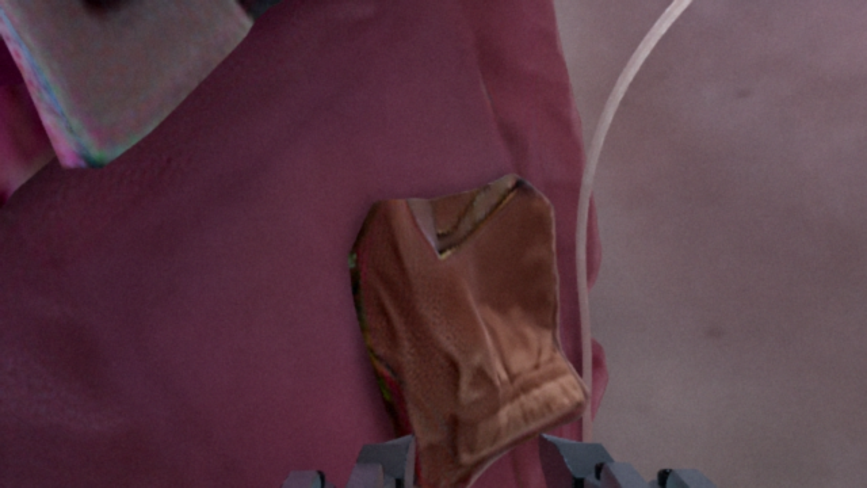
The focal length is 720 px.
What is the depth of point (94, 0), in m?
0.113
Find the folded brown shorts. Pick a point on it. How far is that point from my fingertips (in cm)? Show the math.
Where the fingertips would meet: pixel (476, 444), depth ~ 22.6 cm
Folded brown shorts: pixel (420, 269), depth ~ 28.7 cm
Forward = object depth - fingertip depth = 28.7 - 22.6 = 6.1 cm
Right of the fingertips ~ -1.9 cm
Down from the fingertips ~ -5.3 cm
Distance = sqrt(forward**2 + right**2 + down**2) = sqrt(6.1**2 + (-1.9)**2 + (-5.3)**2) = 8.3 cm
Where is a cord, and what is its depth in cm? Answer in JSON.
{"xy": [596, 141], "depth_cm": 39.0}
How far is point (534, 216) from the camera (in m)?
0.388
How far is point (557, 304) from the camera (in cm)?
40.6
